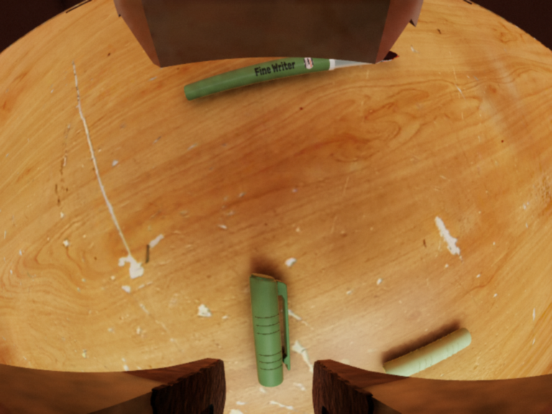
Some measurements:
Is the light green pen cap near (x=443, y=346) less than 5 cm away from where the picture was taken? Return JSON.
=> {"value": false}
Judging from the image, how far is the light green pen cap near (x=443, y=346) from the point at (x=466, y=195) (centimeters)? No need to be exact. Return JSON.
=> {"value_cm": 9}
Distance from the point at (x=194, y=173) to the dark green pen cap near (x=261, y=287) (centimeters)? No need to be exact. Return JSON.
=> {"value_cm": 6}
